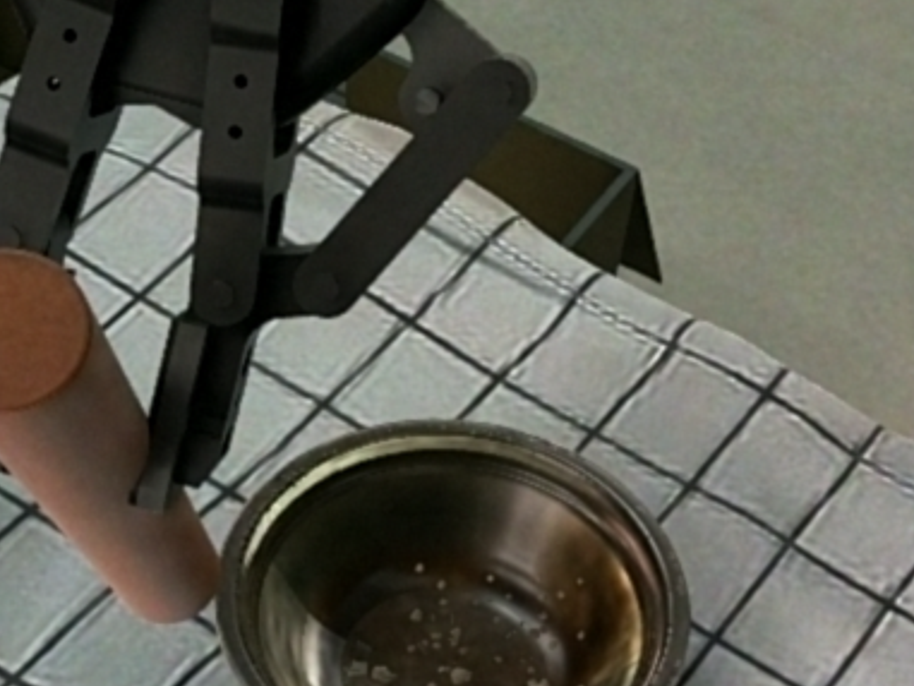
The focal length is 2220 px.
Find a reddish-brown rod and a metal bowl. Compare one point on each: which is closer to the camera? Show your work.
Reddish-brown rod: pixel (63, 440), depth ≈ 35.7 cm
Metal bowl: pixel (557, 593), depth ≈ 67.2 cm
Compare the depths: 35.7 < 67.2
Closer to the camera: reddish-brown rod
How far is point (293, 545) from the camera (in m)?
0.645
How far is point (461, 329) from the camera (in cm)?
75.8
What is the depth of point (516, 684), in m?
0.657
